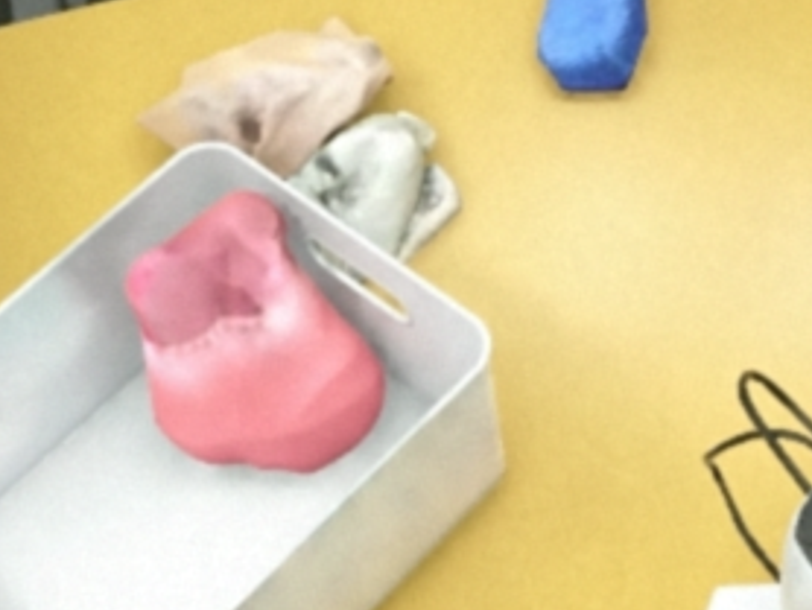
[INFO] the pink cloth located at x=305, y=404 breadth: 15 centimetres
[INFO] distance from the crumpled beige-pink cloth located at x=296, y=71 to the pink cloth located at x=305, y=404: 30 centimetres
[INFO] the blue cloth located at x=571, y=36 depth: 173 centimetres
